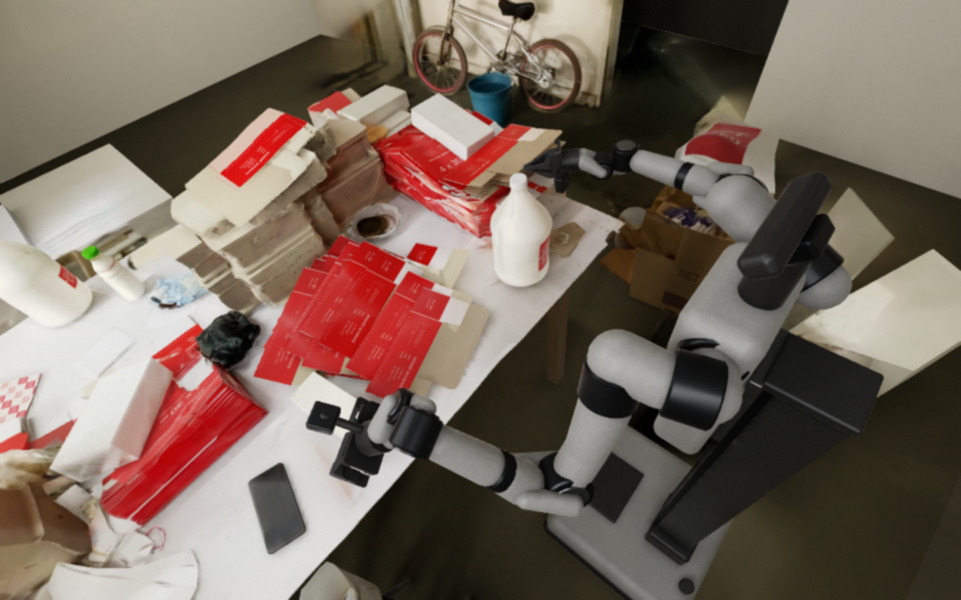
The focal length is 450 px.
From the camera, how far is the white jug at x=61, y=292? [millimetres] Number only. 1288
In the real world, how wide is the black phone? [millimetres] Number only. 84
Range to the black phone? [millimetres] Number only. 963
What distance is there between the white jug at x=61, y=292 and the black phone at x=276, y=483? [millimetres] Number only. 920
